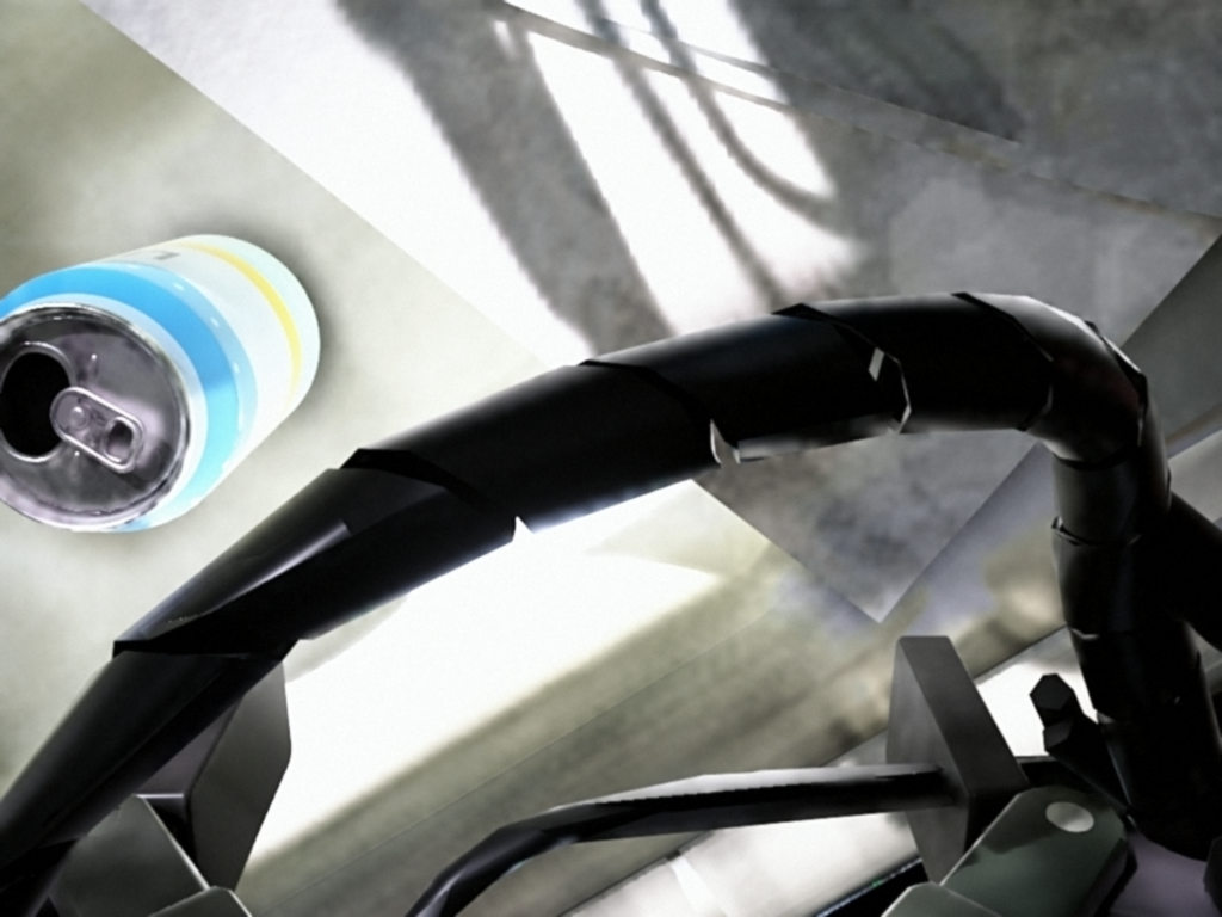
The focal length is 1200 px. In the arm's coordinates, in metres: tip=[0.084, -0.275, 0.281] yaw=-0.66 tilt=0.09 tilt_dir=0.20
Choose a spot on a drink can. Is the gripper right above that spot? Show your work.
Drink can: pixel (94, 426)
Where the gripper would land: (560, 341)
Offset right in the picture ≈ -0.110 m
Offset up in the picture ≈ 0.006 m (as if seen from straight overhead; perspective puts the point's pixel below the landing spot)
Picture right, in the arm's axes = (cos(yaw), sin(yaw)) = (cos(-0.66), sin(-0.66)) = (0.790, -0.613)
Picture up, in the arm's axes = (-sin(yaw), cos(yaw)) = (0.613, 0.790)
Move = offset right × picture right + offset up × picture up = -0.110 × (0.790, -0.613) + 0.006 × (0.613, 0.790) = (-0.083, 0.072) m
New position = tip + move = (0.084, -0.275) + (-0.083, 0.072) = (0.001, -0.203) m
Length of the move = √((-0.083)² + 0.072²) = 0.110 m
Lined up (within 0.02 m)? 0.110 ≥ 0.02, so no
